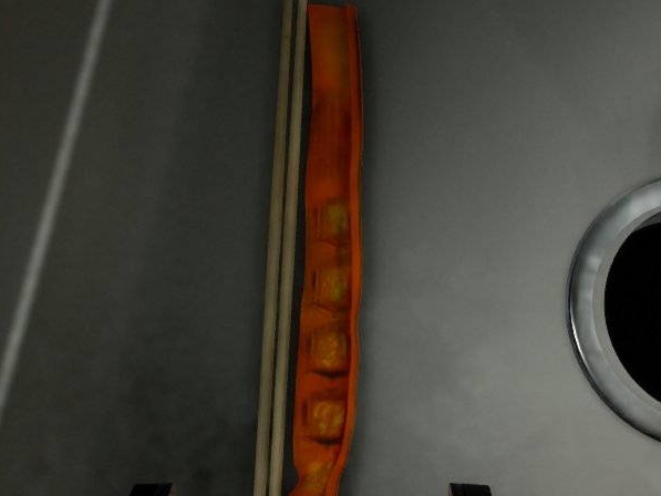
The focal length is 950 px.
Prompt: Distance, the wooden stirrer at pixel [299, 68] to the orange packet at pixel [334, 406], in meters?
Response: 0.144

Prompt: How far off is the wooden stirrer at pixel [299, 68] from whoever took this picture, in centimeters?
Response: 40.6

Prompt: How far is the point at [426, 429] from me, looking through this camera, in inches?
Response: 15.3

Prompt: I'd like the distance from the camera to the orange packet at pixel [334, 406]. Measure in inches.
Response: 15.1

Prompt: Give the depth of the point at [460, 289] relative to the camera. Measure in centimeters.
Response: 39.9

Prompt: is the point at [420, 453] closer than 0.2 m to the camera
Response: no

